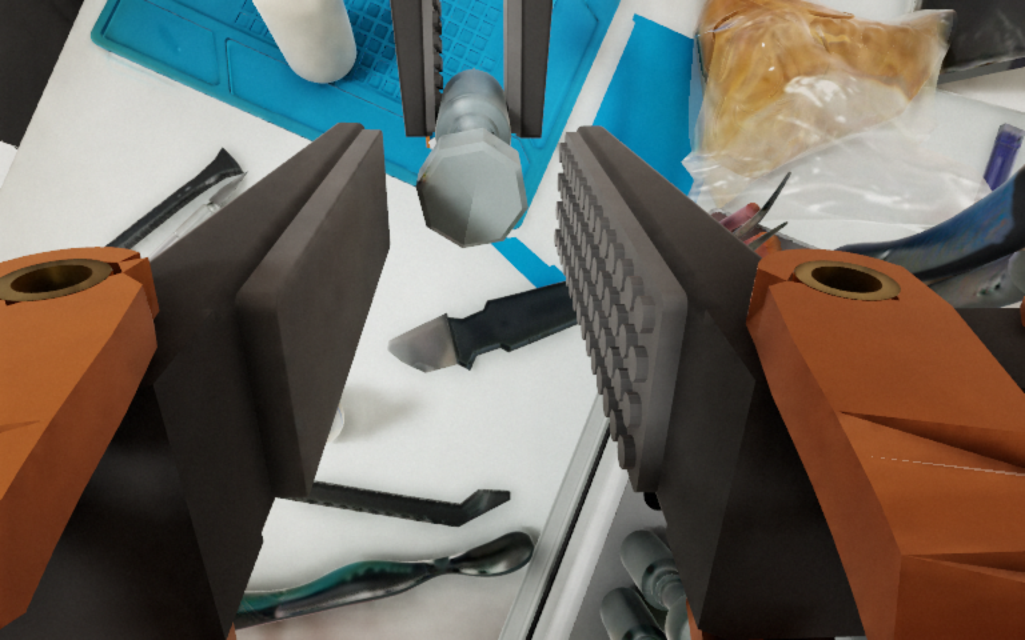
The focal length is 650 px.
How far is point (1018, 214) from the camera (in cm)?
15.4
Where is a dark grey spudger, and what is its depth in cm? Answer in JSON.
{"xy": [147, 222], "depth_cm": 30.3}
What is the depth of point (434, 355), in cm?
31.0
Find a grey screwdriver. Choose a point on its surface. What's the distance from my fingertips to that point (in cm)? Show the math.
Where the fingertips would meet: pixel (471, 192), depth ≈ 10.8 cm
Grey screwdriver: pixel (467, 199), depth ≈ 10.2 cm
Ahead = object depth - fingertip depth = 10.2 - 10.8 = -0.6 cm
Right of the fingertips ≈ 0.0 cm
Down from the fingertips ≈ 0.2 cm
Distance = √(ahead² + right² + down²) = √((-0.6)² + 0.0² + 0.2²) = 0.6 cm
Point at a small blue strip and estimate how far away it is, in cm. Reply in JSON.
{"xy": [526, 267], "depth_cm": 31.6}
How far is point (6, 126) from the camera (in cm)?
67.2
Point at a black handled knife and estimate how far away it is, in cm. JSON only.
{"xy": [489, 327], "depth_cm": 30.9}
